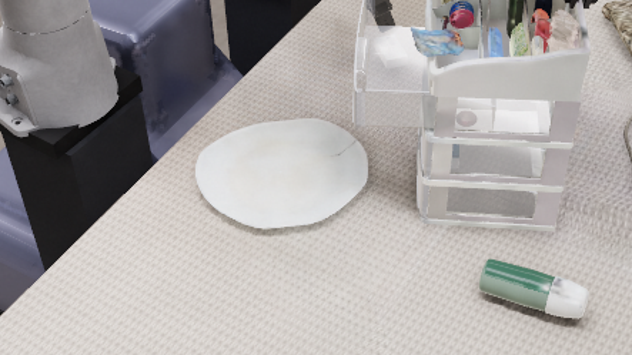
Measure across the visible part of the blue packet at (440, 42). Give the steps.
Real size: about 4.8 cm
Edges: (415, 41), (463, 43)
Size in the image = sqrt((463 - 415)^2 + (43 - 41)^2) = 48 px
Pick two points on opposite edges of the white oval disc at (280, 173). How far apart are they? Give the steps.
Real size: about 20.7 cm
Edges: (196, 182), (367, 165)
Size in the image = sqrt((367 - 196)^2 + (182 - 165)^2) = 172 px
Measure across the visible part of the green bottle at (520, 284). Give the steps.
Real size: about 6.9 cm
Edges: (480, 273), (548, 293)
Size in the image = sqrt((548 - 480)^2 + (293 - 273)^2) = 71 px
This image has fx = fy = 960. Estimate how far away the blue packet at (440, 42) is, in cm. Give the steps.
Depth = focal length * real size / size in the image = 960 * 4.8 / 48 = 96.0 cm
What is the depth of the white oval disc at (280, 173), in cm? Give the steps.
Depth = focal length * real size / size in the image = 960 * 20.7 / 172 = 115.5 cm
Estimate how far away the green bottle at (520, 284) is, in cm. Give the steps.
Depth = focal length * real size / size in the image = 960 * 6.9 / 71 = 93.3 cm
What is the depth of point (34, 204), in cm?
139.8
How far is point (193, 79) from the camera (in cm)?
153.8
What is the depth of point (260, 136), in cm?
122.6
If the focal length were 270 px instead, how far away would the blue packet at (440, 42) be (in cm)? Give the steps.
Depth = focal length * real size / size in the image = 270 * 4.8 / 48 = 27.0 cm
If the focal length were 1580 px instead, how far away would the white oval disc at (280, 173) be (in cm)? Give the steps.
Depth = focal length * real size / size in the image = 1580 * 20.7 / 172 = 190.2 cm
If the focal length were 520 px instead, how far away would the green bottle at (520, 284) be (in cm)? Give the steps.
Depth = focal length * real size / size in the image = 520 * 6.9 / 71 = 50.5 cm
